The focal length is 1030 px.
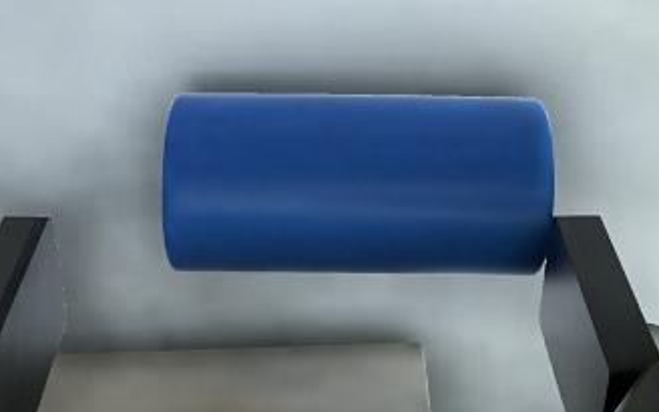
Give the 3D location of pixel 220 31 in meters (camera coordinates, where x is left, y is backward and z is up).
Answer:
(0.019, -0.177, 0.030)

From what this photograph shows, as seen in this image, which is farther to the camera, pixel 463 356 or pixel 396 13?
pixel 463 356

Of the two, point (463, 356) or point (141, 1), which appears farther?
point (463, 356)

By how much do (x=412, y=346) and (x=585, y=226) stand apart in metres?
0.064

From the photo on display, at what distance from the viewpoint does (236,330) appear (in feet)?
0.692

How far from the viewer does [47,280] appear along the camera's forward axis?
15.7 cm

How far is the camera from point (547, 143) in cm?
16.2

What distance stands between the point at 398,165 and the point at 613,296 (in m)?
0.039

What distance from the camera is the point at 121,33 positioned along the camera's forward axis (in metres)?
0.177

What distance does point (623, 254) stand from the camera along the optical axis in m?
0.200

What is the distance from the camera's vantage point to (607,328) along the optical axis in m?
0.135

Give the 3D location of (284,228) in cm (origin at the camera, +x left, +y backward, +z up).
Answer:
(0.7, -16.2, -0.3)

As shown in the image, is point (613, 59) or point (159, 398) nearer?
point (613, 59)

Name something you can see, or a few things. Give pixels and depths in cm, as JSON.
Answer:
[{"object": "blue cylinder block", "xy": [220, 177], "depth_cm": 16.0}]

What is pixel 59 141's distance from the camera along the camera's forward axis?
0.618ft

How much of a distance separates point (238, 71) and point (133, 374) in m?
0.067

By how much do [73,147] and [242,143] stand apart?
0.043 metres

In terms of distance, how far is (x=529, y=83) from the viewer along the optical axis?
0.594 feet
